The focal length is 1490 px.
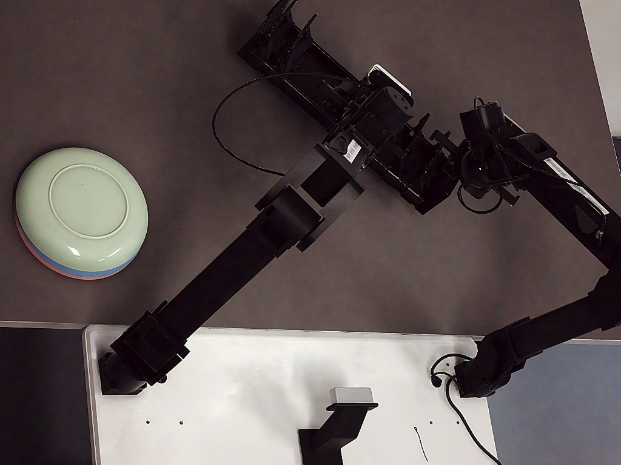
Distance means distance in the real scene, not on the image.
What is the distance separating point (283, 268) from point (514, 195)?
1.663ft

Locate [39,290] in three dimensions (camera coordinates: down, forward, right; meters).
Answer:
(0.081, 2.075, -0.379)

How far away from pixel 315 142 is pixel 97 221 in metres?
0.454

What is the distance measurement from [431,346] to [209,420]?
0.425m

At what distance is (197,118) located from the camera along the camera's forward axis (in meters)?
2.315

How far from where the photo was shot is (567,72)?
2764 millimetres

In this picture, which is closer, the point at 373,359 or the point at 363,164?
the point at 363,164

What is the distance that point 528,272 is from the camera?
99.66 inches

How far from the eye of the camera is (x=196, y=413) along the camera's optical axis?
2.115 m

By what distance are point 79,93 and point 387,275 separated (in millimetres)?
567

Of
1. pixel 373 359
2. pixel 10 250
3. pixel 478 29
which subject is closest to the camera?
pixel 10 250

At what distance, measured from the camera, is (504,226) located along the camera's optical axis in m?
2.544

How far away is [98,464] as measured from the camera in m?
2.018

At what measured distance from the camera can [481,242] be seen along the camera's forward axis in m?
2.504

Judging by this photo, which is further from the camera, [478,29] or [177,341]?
[478,29]

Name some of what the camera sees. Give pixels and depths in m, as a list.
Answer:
- green plate [86,223]: 2.097 m
- blue plate [84,274]: 2.100 m
- pink plate [28,246]: 2.088 m

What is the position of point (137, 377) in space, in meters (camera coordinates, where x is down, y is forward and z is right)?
(0.196, 2.004, -0.234)

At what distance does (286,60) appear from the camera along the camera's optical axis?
234.6 centimetres
